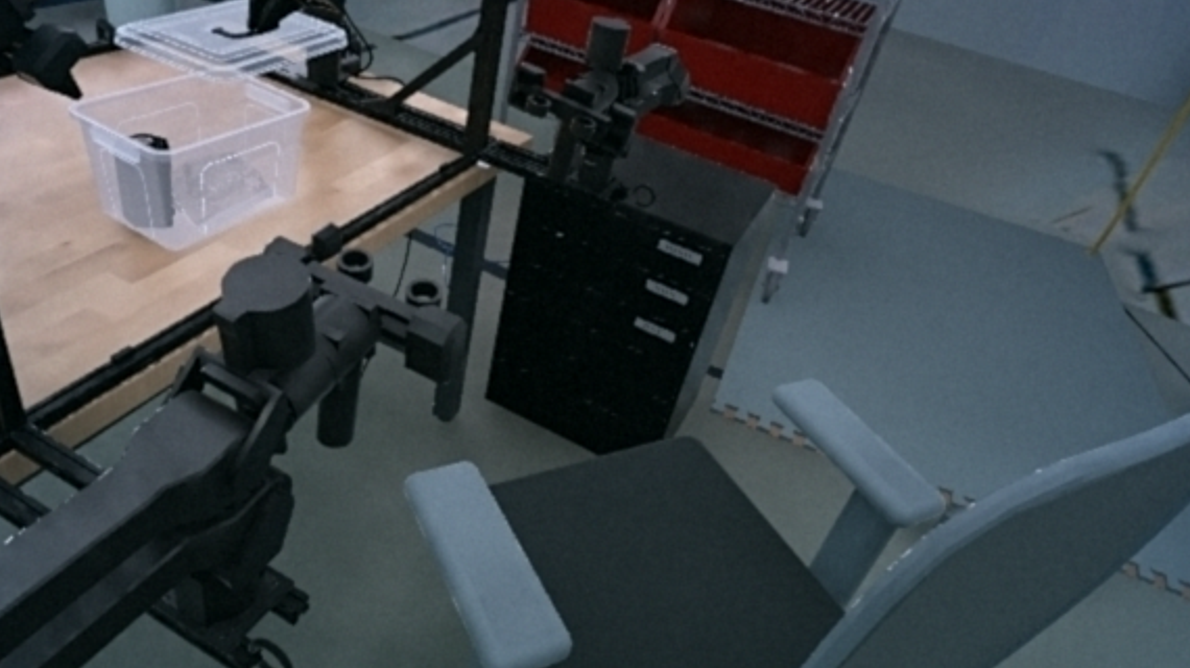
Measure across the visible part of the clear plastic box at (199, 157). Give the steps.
True size ≈ 26.7 cm
Endpoints: (96, 183), (300, 132)
Size in the image = sqrt((300 - 96)^2 + (183 - 132)^2) = 210 px
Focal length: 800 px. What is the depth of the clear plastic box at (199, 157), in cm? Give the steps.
Distance from the camera = focal length * true size / size in the image = 800 * 26.7 / 210 = 101.7 cm
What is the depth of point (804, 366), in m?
2.364
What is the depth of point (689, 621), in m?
1.030
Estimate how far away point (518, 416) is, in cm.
200.1
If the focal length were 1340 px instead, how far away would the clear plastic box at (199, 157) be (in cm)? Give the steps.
Distance from the camera = focal length * true size / size in the image = 1340 * 26.7 / 210 = 170.4 cm
